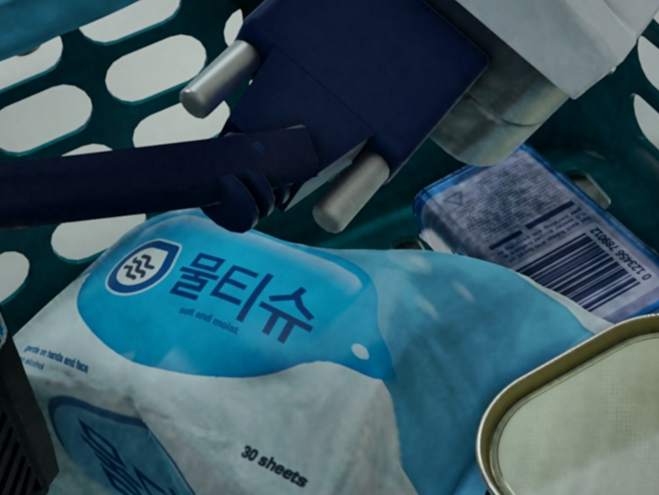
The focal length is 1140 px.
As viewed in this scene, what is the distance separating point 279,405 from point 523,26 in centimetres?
12.0

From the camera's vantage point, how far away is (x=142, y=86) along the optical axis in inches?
17.28

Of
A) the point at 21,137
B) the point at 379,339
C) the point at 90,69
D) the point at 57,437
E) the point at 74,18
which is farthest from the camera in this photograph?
the point at 21,137

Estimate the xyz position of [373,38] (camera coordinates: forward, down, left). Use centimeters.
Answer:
(12.2, -2.3, -0.5)

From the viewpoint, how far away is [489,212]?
0.300m

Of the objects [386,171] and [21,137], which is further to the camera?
[21,137]

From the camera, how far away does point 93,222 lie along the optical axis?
384mm

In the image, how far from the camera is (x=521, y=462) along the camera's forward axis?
0.208 metres

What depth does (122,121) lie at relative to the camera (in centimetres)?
31.1

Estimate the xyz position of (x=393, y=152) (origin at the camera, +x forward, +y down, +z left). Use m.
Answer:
(0.118, -0.010, -0.007)

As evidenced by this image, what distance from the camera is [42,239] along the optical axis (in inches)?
12.64

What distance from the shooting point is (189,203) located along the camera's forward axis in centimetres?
11.1

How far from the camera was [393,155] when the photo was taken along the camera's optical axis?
0.118 meters

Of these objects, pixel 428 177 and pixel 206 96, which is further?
pixel 428 177

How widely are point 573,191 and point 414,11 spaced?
0.180 metres

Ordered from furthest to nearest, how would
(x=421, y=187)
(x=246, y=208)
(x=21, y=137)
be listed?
(x=21, y=137) → (x=421, y=187) → (x=246, y=208)

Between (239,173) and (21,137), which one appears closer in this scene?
(239,173)

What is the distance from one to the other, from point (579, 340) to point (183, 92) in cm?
14.7

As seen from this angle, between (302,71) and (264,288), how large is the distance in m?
0.129

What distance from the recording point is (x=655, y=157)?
11.89 inches

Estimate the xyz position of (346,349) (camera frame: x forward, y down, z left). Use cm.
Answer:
(22.9, 2.1, -0.3)

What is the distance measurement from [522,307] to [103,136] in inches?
5.15

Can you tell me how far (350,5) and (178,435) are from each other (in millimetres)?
129
